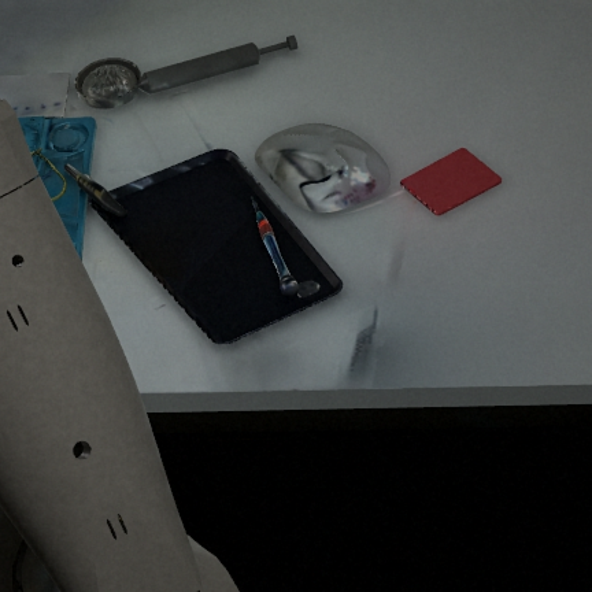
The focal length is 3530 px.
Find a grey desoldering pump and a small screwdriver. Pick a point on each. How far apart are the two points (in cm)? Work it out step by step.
Grey desoldering pump: at (202, 73), depth ≈ 287.5 cm
Small screwdriver: at (266, 235), depth ≈ 271.9 cm
Offset across the image ≈ 14.3 cm
Depth offset = 287.5 − 271.9 = 15.6 cm
Distance = √(offset across the image² + depth offset²) = √(14.3² + 15.6²) = 21.2 cm
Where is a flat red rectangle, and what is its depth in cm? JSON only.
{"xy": [463, 170], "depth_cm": 275.5}
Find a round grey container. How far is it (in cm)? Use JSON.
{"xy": [125, 97], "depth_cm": 287.3}
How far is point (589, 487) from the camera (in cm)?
351.6
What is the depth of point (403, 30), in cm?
290.0
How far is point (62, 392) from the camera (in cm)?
201.8
